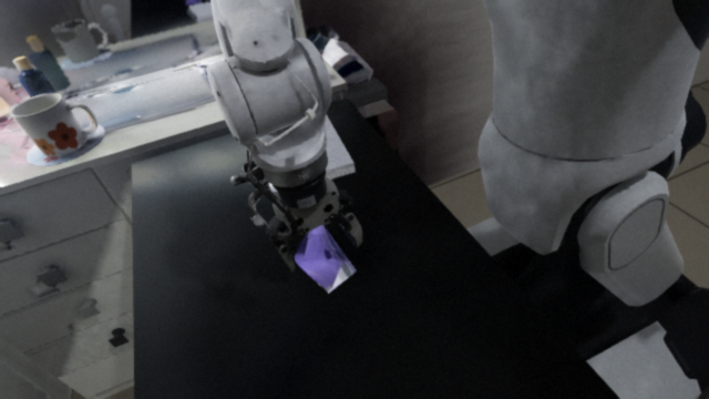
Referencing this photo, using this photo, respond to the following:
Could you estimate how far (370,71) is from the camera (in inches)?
47.12

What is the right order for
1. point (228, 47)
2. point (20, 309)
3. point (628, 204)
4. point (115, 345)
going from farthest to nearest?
point (115, 345), point (20, 309), point (628, 204), point (228, 47)

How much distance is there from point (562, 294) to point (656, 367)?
215 millimetres

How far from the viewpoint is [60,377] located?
110.6cm

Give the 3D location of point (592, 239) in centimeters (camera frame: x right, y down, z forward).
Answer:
(32.3, 5.5, 54.4)

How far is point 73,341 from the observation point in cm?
104.9

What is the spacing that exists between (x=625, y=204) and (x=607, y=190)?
2.7 centimetres

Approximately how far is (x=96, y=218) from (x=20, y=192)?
0.460ft

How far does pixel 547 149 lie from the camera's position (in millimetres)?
485

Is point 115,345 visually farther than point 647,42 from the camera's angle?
Yes

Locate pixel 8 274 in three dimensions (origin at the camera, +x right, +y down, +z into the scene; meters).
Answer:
(-0.747, 0.161, 0.863)

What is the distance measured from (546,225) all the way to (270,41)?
428 mm

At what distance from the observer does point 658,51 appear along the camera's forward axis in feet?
1.21

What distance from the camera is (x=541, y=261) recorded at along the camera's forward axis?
971 mm

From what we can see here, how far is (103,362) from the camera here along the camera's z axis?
1.14 meters

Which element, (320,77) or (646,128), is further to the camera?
(646,128)

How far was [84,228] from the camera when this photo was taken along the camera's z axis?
871 millimetres
